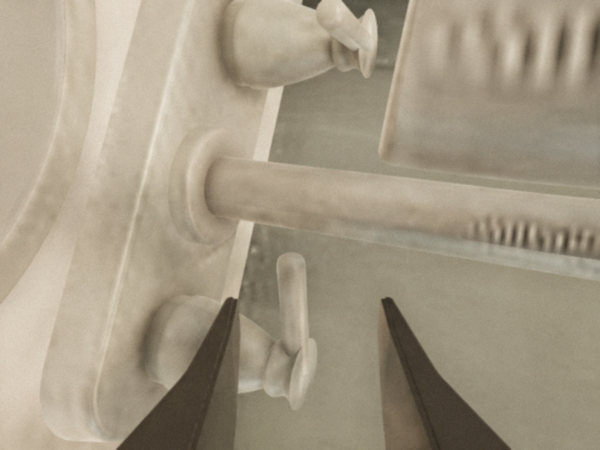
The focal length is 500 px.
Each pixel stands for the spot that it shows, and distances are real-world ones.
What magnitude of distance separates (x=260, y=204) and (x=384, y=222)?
0.116 feet

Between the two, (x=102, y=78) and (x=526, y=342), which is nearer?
(x=102, y=78)

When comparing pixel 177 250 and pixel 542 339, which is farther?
pixel 542 339

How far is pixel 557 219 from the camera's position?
11.1 centimetres

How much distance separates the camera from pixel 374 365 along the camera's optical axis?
0.195 metres

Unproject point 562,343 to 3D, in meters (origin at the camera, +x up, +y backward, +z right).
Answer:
(-0.041, -0.174, 0.091)

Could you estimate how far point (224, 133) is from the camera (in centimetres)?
15.2

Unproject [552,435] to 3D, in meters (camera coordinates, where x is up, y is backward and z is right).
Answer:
(-0.071, -0.170, 0.085)

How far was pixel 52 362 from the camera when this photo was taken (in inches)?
4.94

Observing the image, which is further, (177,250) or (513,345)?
(513,345)

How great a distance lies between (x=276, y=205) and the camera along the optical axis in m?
0.138

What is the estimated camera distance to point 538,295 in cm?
18.0

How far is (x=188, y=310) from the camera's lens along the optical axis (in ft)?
0.461

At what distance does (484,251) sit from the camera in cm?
11.9

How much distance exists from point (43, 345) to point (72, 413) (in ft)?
0.061

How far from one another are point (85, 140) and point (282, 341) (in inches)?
2.89

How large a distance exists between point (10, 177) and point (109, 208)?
24mm

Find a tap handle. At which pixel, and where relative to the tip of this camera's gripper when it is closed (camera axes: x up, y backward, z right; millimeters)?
[286, 369], offset (-14, -4, -6)
